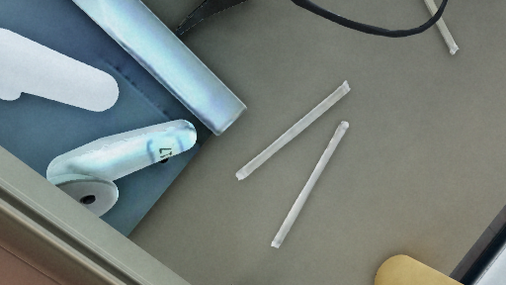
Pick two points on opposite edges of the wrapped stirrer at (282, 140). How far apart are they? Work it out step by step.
Physical size ≈ 14.4 cm
Edge pixels: (238, 178), (348, 85)
Size in pixels = √((348 - 238)² + (178 - 85)²) = 144 px
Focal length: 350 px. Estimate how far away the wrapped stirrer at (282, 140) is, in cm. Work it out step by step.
Distance = focal length · physical size / size in pixels = 350 · 14.4 / 144 = 35.0 cm
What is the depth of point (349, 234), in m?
0.38
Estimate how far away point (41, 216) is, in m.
0.18
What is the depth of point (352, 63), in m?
0.36
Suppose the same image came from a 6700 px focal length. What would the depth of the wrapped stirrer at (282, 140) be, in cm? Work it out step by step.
Distance = focal length · physical size / size in pixels = 6700 · 14.4 / 144 = 670.0 cm
